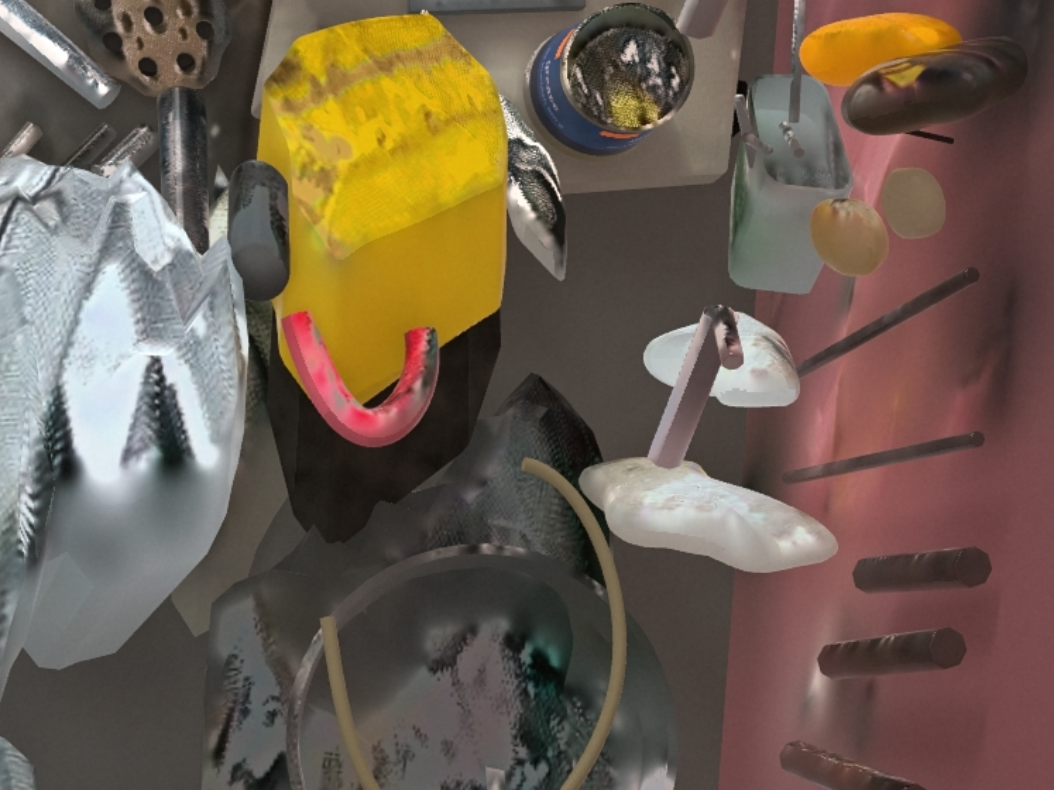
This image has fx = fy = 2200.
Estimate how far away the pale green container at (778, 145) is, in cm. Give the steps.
True span ≈ 7.6 cm
Opposite edges: (739, 144), (845, 148)
Span in the image = √((845 − 739)² + (148 − 144)²) = 106 px
Distance = focal length × true span ÷ span in the image = 2200 × 7.6 ÷ 106 = 157.7 cm
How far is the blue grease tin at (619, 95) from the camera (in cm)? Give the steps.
True span ≈ 9.4 cm
Opposite edges: (572, 25), (647, 136)
Span in the image = √((647 − 572)² + (136 − 25)²) = 134 px
Distance = focal length × true span ÷ span in the image = 2200 × 9.4 ÷ 134 = 154.3 cm
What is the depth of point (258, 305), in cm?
158.4
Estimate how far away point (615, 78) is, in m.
1.543
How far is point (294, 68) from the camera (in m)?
1.489
